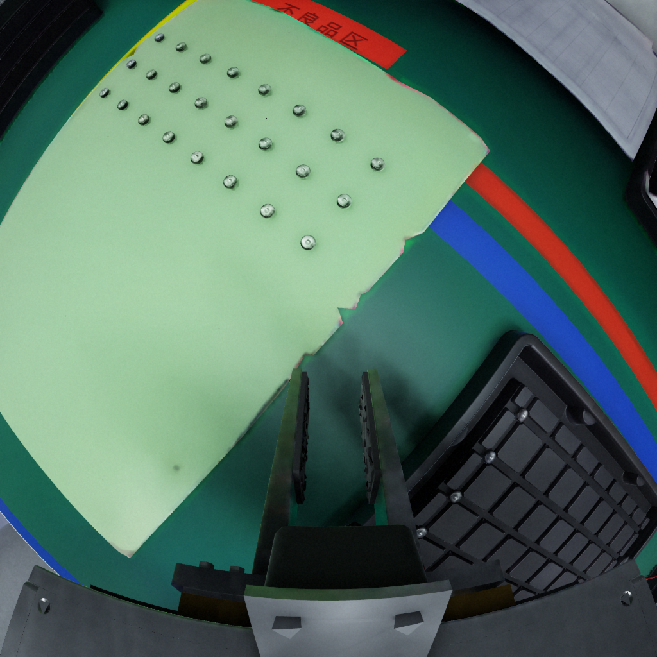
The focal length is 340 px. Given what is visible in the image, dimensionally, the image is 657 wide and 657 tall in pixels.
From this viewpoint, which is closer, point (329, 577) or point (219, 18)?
point (329, 577)

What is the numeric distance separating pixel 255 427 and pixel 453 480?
4.89 inches

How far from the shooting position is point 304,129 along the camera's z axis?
18.8cm

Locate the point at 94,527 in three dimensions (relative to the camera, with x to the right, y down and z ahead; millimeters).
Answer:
(-193, 164, 202)

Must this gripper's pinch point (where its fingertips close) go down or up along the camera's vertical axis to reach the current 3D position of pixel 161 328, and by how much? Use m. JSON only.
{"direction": "up", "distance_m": 0.028}

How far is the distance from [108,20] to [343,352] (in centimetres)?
38.9

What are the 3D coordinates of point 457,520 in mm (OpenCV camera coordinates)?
(82, 122, 183)

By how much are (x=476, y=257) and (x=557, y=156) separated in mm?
114

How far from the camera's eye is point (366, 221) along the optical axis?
191 mm

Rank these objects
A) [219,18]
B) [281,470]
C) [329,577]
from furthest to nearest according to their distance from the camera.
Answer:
[219,18] > [281,470] > [329,577]

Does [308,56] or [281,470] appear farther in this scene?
[308,56]

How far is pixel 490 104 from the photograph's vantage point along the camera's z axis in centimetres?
18.9

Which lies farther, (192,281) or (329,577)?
(192,281)

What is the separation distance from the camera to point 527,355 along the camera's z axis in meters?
0.187

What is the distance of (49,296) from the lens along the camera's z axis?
0.638 feet

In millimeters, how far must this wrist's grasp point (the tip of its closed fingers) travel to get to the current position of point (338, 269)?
75

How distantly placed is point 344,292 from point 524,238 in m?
0.125

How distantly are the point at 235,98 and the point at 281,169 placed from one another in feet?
0.221

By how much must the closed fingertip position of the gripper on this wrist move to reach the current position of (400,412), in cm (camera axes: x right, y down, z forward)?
(4.0, 2.3, 4.9)

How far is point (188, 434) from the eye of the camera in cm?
19.7

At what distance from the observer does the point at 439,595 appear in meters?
0.033

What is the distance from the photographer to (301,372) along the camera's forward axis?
14.2 cm

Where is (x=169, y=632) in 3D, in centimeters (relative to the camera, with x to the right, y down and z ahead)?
(-3.4, 6.5, 4.7)

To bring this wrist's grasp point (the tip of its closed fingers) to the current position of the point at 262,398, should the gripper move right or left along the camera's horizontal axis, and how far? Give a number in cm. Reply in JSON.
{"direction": "left", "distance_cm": 4.1}

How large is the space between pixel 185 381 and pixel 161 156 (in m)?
0.149

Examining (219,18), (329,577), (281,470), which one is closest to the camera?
(329,577)

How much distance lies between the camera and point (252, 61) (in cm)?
18.6
